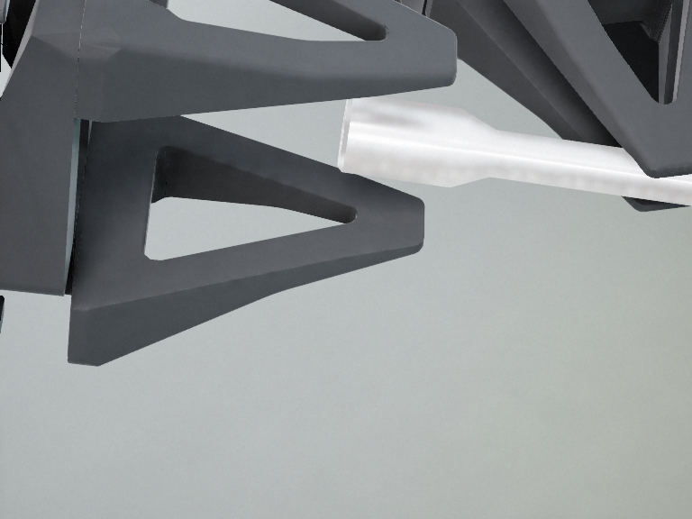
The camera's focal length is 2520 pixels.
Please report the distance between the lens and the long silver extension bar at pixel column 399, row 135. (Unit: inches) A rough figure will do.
21 in

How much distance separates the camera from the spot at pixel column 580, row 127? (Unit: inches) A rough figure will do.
21 in

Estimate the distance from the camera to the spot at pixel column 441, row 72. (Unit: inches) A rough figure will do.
20 in

